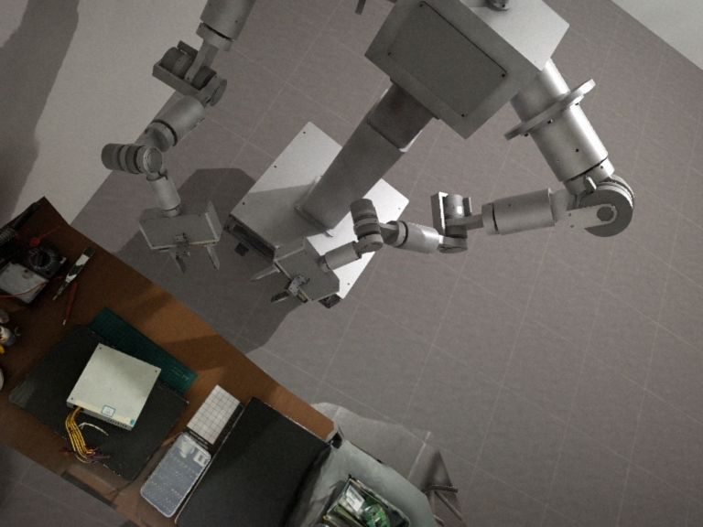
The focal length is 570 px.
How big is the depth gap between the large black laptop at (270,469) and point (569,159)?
0.7 ft.

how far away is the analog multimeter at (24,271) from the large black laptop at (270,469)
2.6 ft.

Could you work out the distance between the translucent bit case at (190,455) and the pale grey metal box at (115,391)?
0.8 ft.

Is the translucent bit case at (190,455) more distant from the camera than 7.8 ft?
No.

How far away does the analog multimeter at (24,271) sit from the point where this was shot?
4.6 ft.

